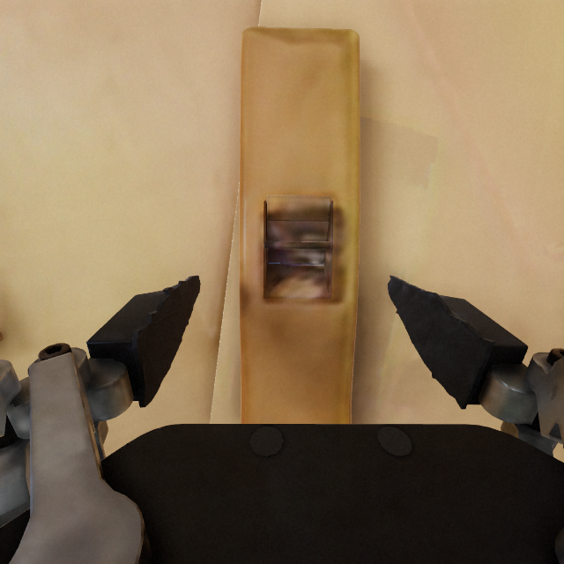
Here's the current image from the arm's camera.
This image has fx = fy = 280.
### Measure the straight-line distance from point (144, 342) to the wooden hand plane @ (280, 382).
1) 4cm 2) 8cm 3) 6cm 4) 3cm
2

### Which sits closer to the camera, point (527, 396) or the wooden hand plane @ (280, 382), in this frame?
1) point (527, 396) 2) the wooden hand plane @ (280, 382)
1

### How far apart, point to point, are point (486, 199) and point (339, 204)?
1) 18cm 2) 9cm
2

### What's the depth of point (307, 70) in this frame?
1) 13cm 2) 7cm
1

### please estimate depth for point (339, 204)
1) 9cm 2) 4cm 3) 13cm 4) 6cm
3

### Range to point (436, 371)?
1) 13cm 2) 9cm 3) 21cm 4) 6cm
2

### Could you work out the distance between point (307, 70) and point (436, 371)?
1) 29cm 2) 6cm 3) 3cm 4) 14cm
4

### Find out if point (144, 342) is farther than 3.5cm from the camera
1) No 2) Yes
2

